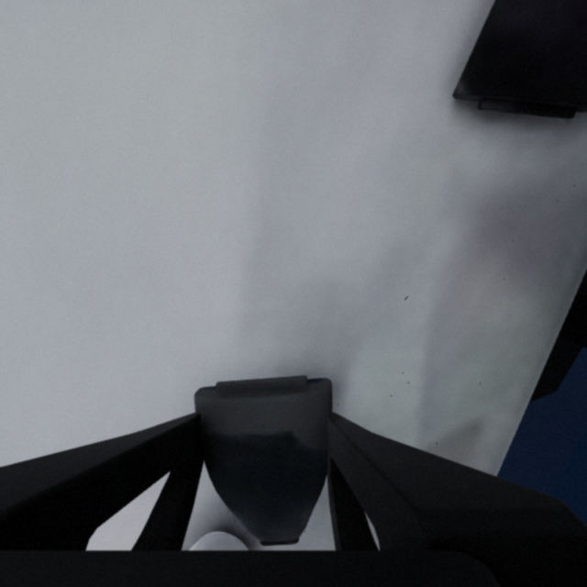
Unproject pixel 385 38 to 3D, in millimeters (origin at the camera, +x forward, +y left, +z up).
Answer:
(108, -28, 77)

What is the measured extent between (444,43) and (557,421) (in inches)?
51.77

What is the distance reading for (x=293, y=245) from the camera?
125 millimetres

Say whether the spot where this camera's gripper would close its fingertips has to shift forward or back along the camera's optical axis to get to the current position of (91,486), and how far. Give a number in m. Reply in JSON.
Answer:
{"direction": "back", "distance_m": 0.060}

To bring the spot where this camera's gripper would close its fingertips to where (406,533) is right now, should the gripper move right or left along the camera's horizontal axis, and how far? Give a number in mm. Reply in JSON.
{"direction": "right", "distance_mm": 22}

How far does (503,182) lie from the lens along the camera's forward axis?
0.389ft

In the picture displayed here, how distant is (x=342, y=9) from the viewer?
10.6 centimetres

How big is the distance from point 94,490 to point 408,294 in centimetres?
10.8

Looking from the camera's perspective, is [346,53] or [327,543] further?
[327,543]

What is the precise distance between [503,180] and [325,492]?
14.1cm

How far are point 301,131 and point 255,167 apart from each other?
0.061ft

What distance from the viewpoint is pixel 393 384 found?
140mm

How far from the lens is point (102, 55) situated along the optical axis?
0.358 ft

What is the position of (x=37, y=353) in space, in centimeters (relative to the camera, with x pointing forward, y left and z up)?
(13.7, 9.9, -2.3)

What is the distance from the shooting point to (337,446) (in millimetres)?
85

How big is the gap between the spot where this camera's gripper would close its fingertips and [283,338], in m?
0.04

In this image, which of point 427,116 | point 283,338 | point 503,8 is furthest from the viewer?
point 283,338

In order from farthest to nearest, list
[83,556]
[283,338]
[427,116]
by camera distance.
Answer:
[283,338] → [427,116] → [83,556]

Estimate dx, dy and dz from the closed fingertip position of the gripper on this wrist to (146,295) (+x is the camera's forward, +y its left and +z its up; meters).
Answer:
(0.017, 0.045, 0.043)

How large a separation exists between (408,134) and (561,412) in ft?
4.25

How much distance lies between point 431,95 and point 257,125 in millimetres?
56

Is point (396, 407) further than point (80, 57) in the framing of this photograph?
Yes

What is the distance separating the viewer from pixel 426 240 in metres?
0.12

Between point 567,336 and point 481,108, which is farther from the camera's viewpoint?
point 567,336

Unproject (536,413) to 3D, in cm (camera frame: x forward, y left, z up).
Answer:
(107.2, -73.2, -36.1)

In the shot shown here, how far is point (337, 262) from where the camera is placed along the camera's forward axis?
0.13 metres

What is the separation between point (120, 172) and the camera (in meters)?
0.12
